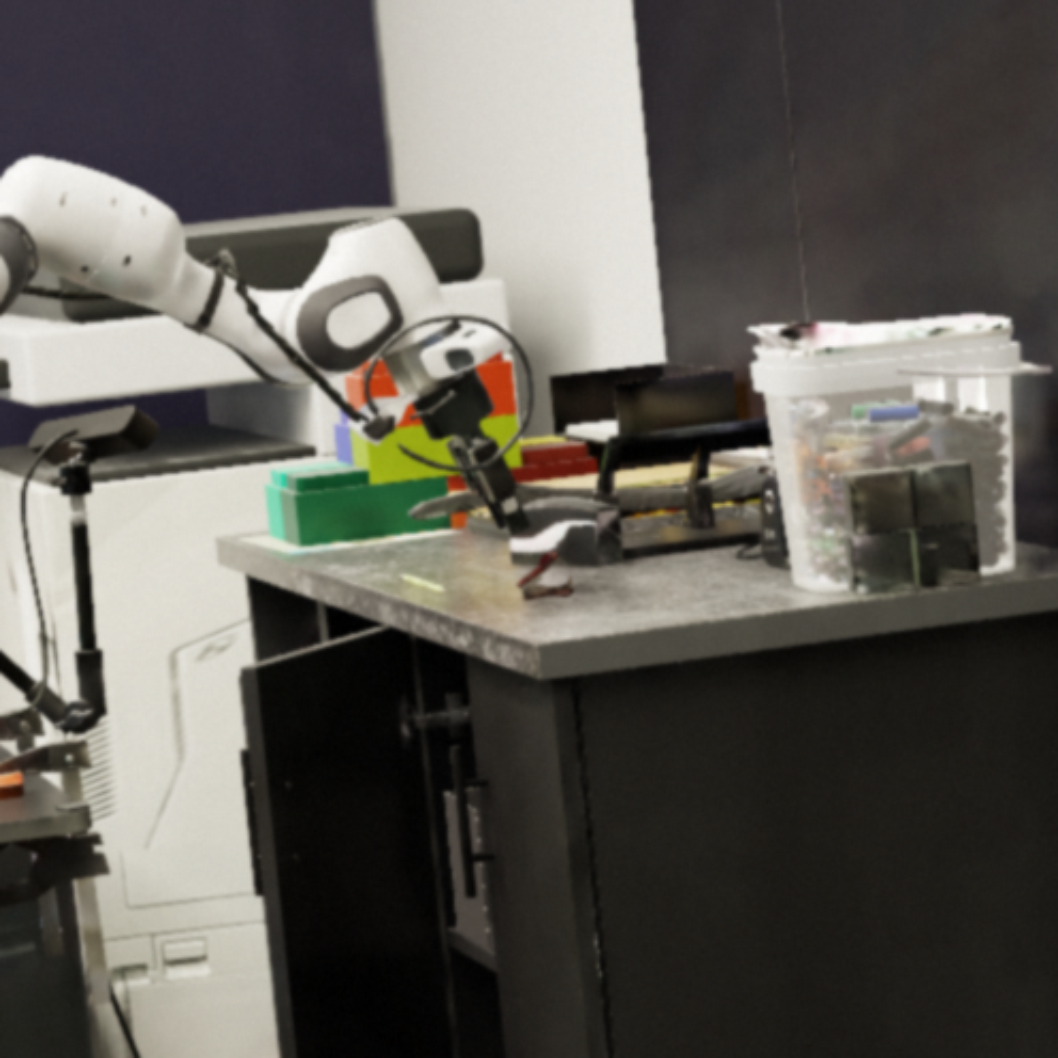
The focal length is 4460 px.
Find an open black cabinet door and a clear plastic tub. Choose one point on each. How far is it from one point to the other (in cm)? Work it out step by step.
Open black cabinet door: pixel (333, 982), depth ≈ 469.3 cm
Clear plastic tub: pixel (822, 406), depth ≈ 437.9 cm
Difference in the image plane ≈ 77.4 cm
Depth difference = 469.3 - 437.9 = 31.4 cm
Distance = √(difference in the image plane² + depth difference²) = √(77.4² + 31.4²) = 83.5 cm
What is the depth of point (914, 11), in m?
4.804
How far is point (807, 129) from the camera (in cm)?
517.3
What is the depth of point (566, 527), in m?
4.872
